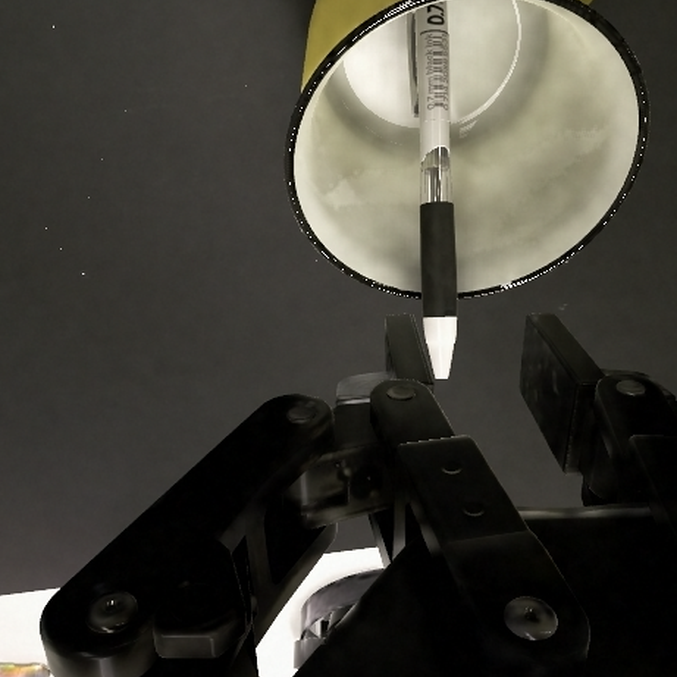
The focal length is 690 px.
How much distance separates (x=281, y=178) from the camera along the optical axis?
0.935 ft

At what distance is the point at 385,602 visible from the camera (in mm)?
82

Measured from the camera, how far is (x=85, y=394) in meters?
0.383

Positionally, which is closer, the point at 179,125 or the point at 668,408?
the point at 668,408

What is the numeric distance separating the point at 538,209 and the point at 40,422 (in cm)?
31.4

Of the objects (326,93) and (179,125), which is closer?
(326,93)

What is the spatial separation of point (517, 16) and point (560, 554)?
0.201 metres

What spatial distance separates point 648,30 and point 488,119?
0.062 m

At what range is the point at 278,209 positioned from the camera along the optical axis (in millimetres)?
296

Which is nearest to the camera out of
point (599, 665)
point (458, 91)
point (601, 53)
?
point (599, 665)

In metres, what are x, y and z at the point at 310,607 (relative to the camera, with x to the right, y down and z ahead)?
(-0.025, 0.243, 0.623)

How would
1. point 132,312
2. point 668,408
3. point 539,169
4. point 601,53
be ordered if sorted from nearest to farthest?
1. point 668,408
2. point 601,53
3. point 539,169
4. point 132,312

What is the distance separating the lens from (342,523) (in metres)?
0.491

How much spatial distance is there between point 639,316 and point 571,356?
9.03 inches

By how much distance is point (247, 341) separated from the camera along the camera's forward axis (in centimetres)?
35.5

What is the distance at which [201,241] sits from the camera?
0.308 m

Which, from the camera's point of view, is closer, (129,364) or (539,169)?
(539,169)

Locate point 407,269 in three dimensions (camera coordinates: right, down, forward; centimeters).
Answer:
(2.2, -2.2, 21.8)

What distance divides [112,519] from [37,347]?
0.576 ft

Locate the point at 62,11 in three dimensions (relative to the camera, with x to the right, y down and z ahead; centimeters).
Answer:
(-9.6, -11.4, 23.5)

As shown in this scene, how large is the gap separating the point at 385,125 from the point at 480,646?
0.720ft

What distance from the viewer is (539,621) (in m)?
0.069

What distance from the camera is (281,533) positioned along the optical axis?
12.1cm
